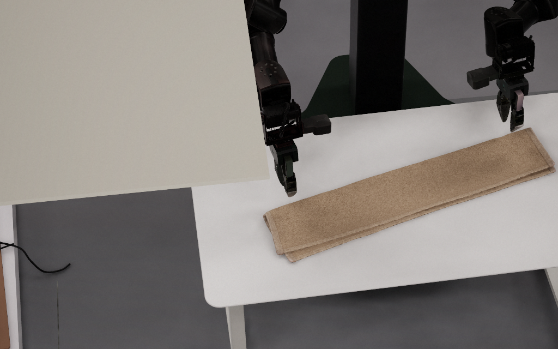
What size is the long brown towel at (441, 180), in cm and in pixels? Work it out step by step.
Actual size ~ 79.1 cm
Edge pixels: (273, 239), (543, 146)
Apparent size = sqrt((543 - 273)**2 + (239 - 146)**2) = 286 px
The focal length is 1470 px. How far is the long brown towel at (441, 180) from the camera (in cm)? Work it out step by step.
Depth = focal length * actual size / apparent size = 1470 * 79.1 / 286 = 406.6 cm
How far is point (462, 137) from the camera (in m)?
4.03
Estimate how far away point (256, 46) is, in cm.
378.9
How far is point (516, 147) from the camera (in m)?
3.99
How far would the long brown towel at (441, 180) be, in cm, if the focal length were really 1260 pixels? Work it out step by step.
Depth = focal length * actual size / apparent size = 1260 * 79.1 / 286 = 348.5 cm
